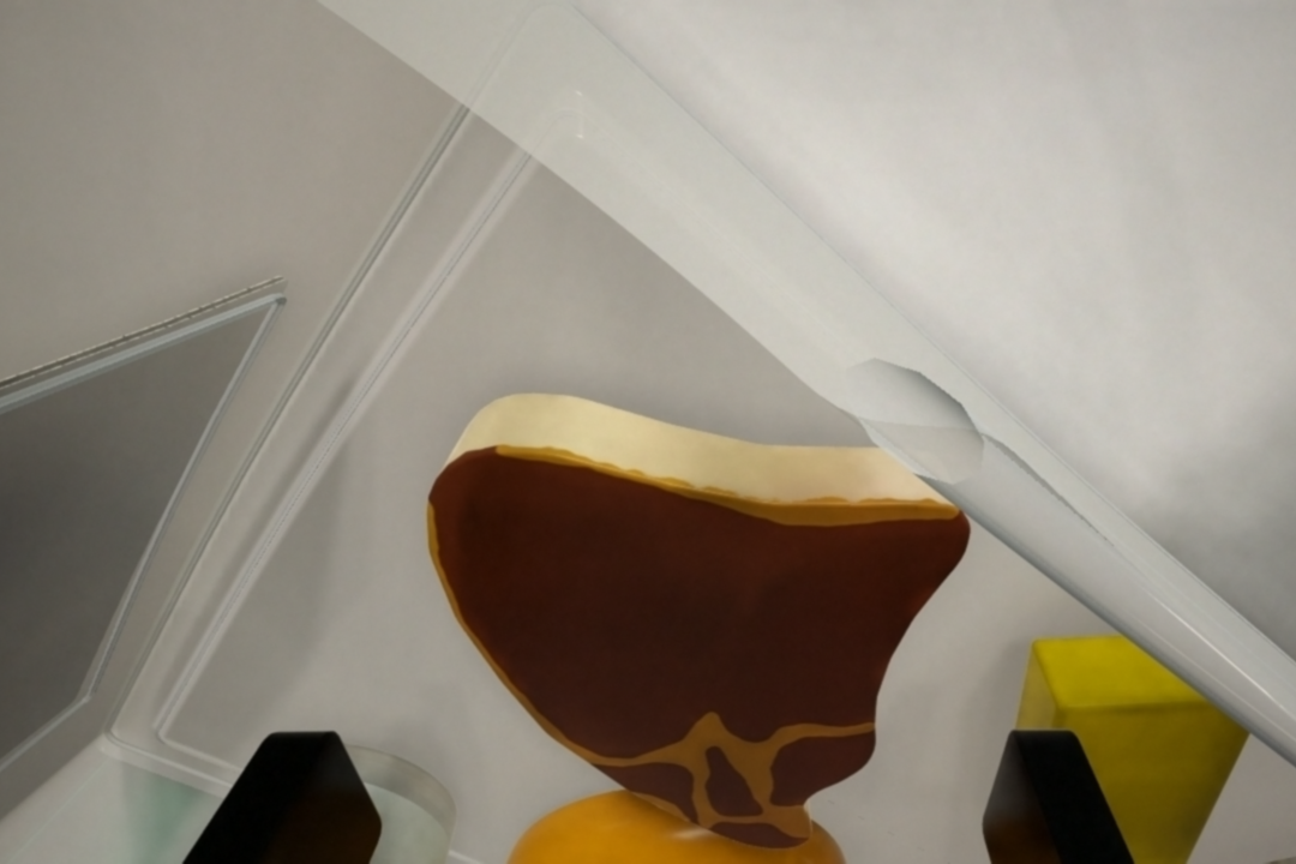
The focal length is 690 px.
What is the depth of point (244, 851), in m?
0.067
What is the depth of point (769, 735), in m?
0.104
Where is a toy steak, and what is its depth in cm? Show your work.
Pixel: (773, 585)
Endpoints: (438, 476), (883, 680)
Size in pixels = √((883 - 438)² + (680 - 476)²) = 490 px
Real size ≈ 6.4 cm
Distance = focal length × real size / size in pixels = 690 × 6.4 / 490 = 9.0 cm
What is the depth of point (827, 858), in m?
0.134
